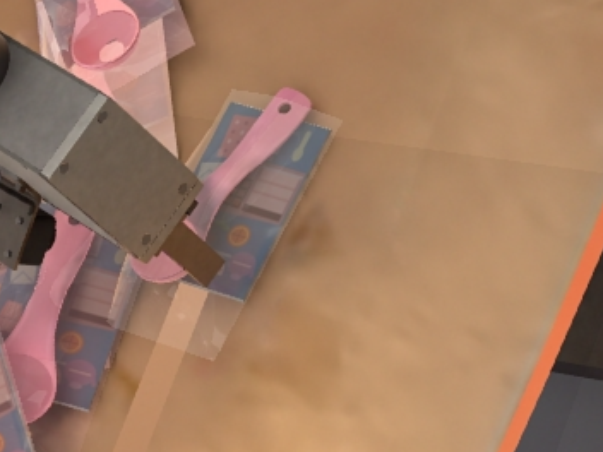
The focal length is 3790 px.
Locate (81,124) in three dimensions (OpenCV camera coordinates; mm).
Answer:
(-92, -42, 1577)

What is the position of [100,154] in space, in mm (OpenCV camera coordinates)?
(-84, -30, 1588)

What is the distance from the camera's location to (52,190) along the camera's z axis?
5.266ft

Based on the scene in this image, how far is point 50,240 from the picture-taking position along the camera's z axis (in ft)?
5.536

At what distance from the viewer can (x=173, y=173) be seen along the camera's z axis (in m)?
1.623

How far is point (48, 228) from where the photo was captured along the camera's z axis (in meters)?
1.678

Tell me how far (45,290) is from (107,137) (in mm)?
197

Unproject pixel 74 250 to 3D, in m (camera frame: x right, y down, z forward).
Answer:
(-0.106, 0.012, 1.774)

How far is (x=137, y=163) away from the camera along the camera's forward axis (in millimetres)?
1605

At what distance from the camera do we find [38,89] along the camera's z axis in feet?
5.242

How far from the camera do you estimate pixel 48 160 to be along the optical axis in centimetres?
157.7

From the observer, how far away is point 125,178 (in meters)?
1.604

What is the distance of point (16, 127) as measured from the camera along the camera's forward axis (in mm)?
1594
